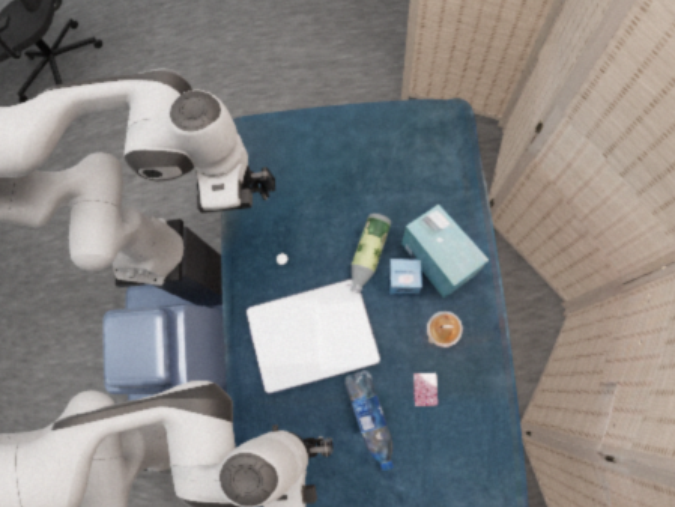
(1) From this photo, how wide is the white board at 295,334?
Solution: 0.302 m
